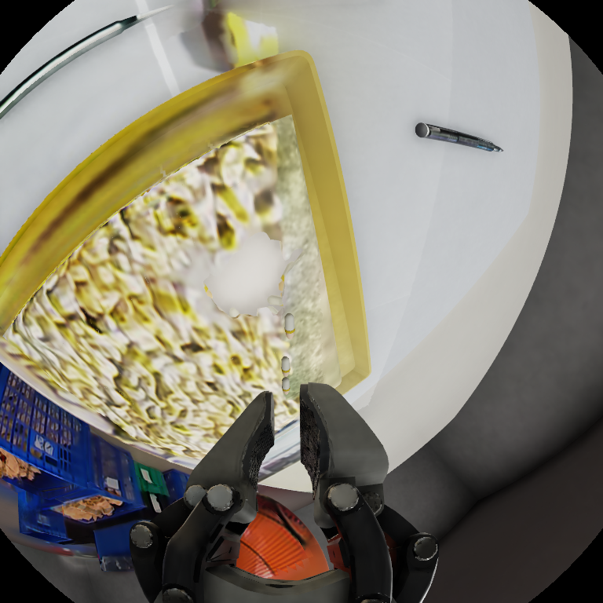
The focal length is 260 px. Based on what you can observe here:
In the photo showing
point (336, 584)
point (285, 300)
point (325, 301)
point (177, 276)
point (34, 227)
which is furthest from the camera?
point (325, 301)

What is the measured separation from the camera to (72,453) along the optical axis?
0.719 metres

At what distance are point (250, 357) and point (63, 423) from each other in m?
1.383

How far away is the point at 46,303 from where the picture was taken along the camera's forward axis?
7.4cm

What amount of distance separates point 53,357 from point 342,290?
0.585 feet

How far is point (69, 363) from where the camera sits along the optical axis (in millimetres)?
96

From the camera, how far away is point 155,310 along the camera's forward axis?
10.7cm

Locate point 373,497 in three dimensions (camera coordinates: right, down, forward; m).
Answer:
(0.021, 0.058, 0.060)

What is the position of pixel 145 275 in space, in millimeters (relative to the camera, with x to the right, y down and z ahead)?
(-67, -11, 98)

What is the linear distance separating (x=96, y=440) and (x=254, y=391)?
4.905 feet

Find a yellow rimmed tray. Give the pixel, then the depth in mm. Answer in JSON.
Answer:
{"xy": [197, 111], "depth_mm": 75}

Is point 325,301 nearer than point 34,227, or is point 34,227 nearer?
point 34,227

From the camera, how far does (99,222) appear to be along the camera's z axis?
0.261 feet

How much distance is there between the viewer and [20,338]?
72mm

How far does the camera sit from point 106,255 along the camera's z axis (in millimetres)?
84

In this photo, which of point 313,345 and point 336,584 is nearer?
point 336,584

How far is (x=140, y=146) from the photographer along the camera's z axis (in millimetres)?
72

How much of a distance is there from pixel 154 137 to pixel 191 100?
0.065ft
